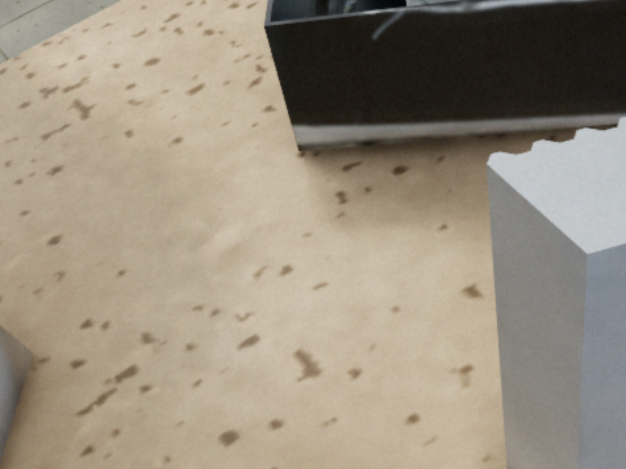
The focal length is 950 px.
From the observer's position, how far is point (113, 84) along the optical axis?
398mm

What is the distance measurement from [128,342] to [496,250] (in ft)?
0.513

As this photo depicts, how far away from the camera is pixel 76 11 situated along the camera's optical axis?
6.564 ft

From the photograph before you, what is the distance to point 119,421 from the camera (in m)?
0.278

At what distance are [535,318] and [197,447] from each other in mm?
126

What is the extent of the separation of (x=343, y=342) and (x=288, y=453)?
4.0 cm

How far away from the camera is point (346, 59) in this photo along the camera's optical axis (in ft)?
1.029

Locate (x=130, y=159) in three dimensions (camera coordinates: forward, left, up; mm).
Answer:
(362, 69, 28)

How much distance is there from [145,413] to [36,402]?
37mm

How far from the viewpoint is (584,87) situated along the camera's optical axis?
0.314m

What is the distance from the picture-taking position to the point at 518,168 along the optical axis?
0.161 metres

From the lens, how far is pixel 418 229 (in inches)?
12.16

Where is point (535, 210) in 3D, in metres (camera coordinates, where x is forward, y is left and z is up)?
(0.155, -0.036, 0.004)

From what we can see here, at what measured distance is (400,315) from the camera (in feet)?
0.937

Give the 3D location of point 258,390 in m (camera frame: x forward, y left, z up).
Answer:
(0.276, 0.016, -0.046)

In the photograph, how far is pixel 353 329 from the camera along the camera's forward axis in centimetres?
28.6

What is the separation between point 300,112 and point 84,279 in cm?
9.3

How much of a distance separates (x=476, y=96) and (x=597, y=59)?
0.040 m
